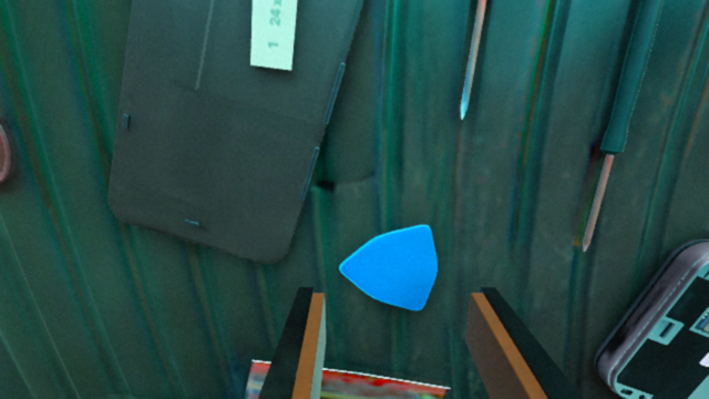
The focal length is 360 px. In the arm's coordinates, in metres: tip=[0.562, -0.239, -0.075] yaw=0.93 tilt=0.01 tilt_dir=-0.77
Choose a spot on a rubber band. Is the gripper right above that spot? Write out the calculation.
Rubber band: at (9, 159)
Spot straight below the gripper: (388, 270)
Offset right in the picture ~ -0.113 m
Offset up in the picture ~ 0.036 m
Picture right, in the arm's axes = (cos(yaw), sin(yaw)) = (cos(0.93), sin(0.93)) = (0.598, 0.802)
Picture up, in the arm's axes = (-sin(yaw), cos(yaw)) = (-0.802, 0.598)
Move = offset right * picture right + offset up * picture up = -0.113 * (0.598, 0.802) + 0.036 * (-0.802, 0.598) = (-0.096, -0.069) m
Target = tip + move = (0.562, -0.239) + (-0.096, -0.069) = (0.466, -0.308) m
Length of the move = sqrt((-0.096)**2 + (-0.069)**2) = 0.118 m
Lined up (within 0.02 m)? 0.118 >= 0.02, so no
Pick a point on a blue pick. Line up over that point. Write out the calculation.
Blue pick: at (406, 272)
Spot straight below the gripper: (388, 270)
Offset right in the picture ~ 0.006 m
Offset up in the picture ~ -0.001 m
Picture right, in the arm's axes = (cos(yaw), sin(yaw)) = (cos(0.93), sin(0.93)) = (0.598, 0.802)
Picture up, in the arm's axes = (-sin(yaw), cos(yaw)) = (-0.802, 0.598)
Move = offset right * picture right + offset up * picture up = 0.006 * (0.598, 0.802) + (-0.001) * (-0.802, 0.598) = (0.004, 0.004) m
Target = tip + move = (0.562, -0.239) + (0.004, 0.004) = (0.566, -0.235) m
Length of the move = sqrt(0.004**2 + 0.004**2) = 0.006 m
Lined up before the move (within 0.02 m)? 0.006 < 0.02, so yes
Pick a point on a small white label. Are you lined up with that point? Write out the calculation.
Small white label: at (270, 21)
Spot straight below the gripper: (388, 270)
Offset right in the picture ~ -0.033 m
Offset up in the picture ~ 0.073 m
Picture right, in the arm's axes = (cos(yaw), sin(yaw)) = (cos(0.93), sin(0.93)) = (0.598, 0.802)
Picture up, in the arm's axes = (-sin(yaw), cos(yaw)) = (-0.802, 0.598)
Move = offset right * picture right + offset up * picture up = -0.033 * (0.598, 0.802) + 0.073 * (-0.802, 0.598) = (-0.078, 0.017) m
Target = tip + move = (0.562, -0.239) + (-0.078, 0.017) = (0.484, -0.222) m
Length of the move = sqrt((-0.078)**2 + 0.017**2) = 0.080 m
Lined up (within 0.02 m)? 0.080 >= 0.02, so no
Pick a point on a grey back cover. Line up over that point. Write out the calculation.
Grey back cover: at (186, 164)
Spot straight below the gripper: (388, 270)
Offset right in the picture ~ -0.061 m
Offset up in the picture ~ 0.035 m
Picture right, in the arm's axes = (cos(yaw), sin(yaw)) = (cos(0.93), sin(0.93)) = (0.598, 0.802)
Picture up, in the arm's axes = (-sin(yaw), cos(yaw)) = (-0.802, 0.598)
Move = offset right * picture right + offset up * picture up = -0.061 * (0.598, 0.802) + 0.035 * (-0.802, 0.598) = (-0.065, -0.028) m
Target = tip + move = (0.562, -0.239) + (-0.065, -0.028) = (0.497, -0.267) m
Length of the move = sqrt((-0.065)**2 + (-0.028)**2) = 0.071 m
Lined up before the move (within 0.02 m)? 0.071 >= 0.02, so no
